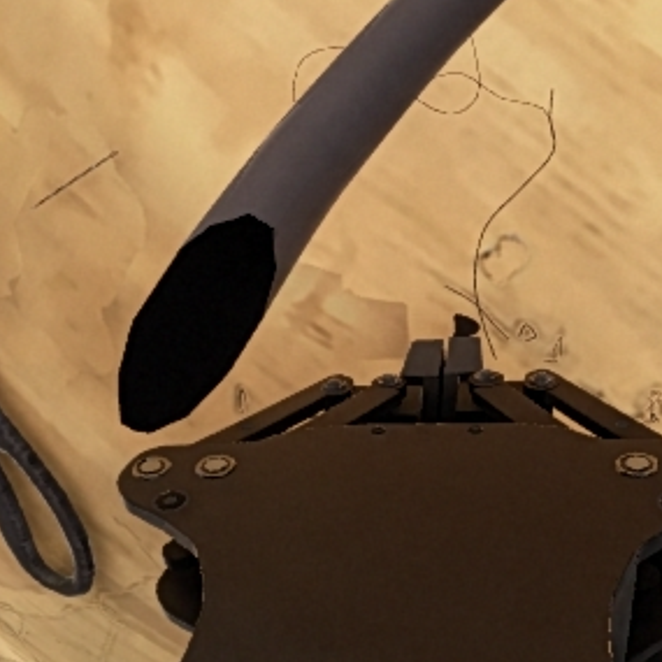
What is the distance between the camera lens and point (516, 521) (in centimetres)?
7.8

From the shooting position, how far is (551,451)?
91 millimetres

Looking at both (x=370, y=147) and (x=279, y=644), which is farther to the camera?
(x=279, y=644)

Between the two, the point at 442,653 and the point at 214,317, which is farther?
the point at 442,653

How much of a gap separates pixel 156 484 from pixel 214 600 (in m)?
0.027

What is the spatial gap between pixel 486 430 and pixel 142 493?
0.052 m

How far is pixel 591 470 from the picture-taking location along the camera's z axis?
0.084 m

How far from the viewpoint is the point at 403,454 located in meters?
0.096

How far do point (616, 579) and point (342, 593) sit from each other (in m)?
0.030

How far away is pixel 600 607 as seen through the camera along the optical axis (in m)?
0.061

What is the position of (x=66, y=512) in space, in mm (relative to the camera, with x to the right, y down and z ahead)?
(-93, 65, 215)

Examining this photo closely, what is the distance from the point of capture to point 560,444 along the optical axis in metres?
0.092

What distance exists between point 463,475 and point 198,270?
2.99 inches

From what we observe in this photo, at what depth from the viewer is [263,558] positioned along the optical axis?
7.7 centimetres

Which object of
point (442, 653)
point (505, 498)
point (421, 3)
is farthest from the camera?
point (505, 498)

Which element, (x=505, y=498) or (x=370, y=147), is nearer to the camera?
(x=370, y=147)

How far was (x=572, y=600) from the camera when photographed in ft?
0.207

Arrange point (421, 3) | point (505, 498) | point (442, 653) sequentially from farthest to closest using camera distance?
point (505, 498) > point (442, 653) > point (421, 3)

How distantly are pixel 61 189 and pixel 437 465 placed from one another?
0.136 metres

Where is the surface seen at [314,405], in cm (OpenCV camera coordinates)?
(-0.3, 1.3, 12.1)

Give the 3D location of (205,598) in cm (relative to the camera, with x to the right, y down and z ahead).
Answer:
(-1.5, 3.0, 7.1)

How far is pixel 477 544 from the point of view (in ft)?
0.245
